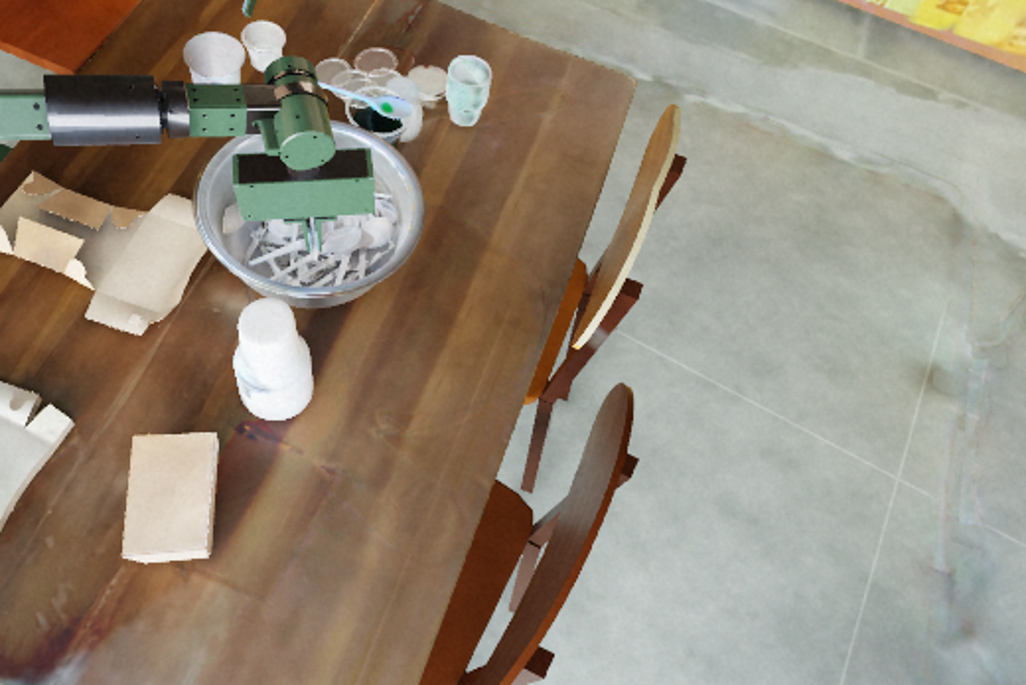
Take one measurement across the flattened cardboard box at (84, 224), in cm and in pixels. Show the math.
Physical size ≈ 28.4 cm
Edges: (21, 183), (183, 288)
Apparent size = √((183 − 21)² + (288 − 183)²) = 193 px
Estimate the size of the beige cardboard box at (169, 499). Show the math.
Physical size ≈ 15.1 cm
Edges: (166, 560), (174, 434)
Apparent size = √((174 − 166)² + (560 − 434)²) = 126 px
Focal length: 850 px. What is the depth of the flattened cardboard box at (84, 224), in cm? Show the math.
Depth = focal length × physical size ÷ apparent size = 850 × 28.4 ÷ 193 = 125.1 cm
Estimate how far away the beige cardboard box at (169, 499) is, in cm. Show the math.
Depth = focal length × physical size ÷ apparent size = 850 × 15.1 ÷ 126 = 101.9 cm
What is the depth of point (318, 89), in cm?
81.1
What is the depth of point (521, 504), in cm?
141.5
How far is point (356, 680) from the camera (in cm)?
100.1
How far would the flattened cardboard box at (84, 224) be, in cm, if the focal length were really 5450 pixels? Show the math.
Depth = focal length × physical size ÷ apparent size = 5450 × 28.4 ÷ 193 = 802.0 cm
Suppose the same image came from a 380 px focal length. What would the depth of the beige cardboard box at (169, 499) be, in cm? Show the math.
Depth = focal length × physical size ÷ apparent size = 380 × 15.1 ÷ 126 = 45.5 cm
